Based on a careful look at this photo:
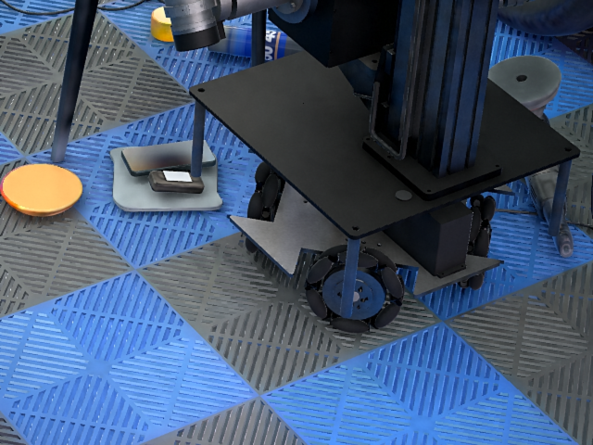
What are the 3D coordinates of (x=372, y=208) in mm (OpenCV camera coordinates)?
(126, -24, 3905)

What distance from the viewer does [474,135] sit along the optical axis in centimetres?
395.5

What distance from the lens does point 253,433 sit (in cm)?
392.6

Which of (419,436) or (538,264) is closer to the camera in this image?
(419,436)

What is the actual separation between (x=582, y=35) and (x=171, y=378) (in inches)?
56.83

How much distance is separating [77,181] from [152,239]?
0.195 metres

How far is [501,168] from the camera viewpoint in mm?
4002

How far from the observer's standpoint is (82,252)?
4279 millimetres

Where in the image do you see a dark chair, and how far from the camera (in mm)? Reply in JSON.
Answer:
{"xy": [74, 48], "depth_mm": 4355}

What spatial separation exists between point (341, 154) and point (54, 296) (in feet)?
1.920

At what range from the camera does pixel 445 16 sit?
3802mm

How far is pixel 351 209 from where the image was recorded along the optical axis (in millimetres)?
3897

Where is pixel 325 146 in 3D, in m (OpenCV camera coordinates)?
(0.050, -0.132, 4.039)

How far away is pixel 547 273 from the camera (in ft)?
14.207

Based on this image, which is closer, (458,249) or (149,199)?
(458,249)

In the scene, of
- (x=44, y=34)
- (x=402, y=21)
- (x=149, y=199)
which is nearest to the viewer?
(x=402, y=21)

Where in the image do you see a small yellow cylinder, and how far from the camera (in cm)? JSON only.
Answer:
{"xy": [157, 31], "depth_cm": 484.3}

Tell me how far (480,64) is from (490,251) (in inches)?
23.09

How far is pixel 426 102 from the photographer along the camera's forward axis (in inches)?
154.31
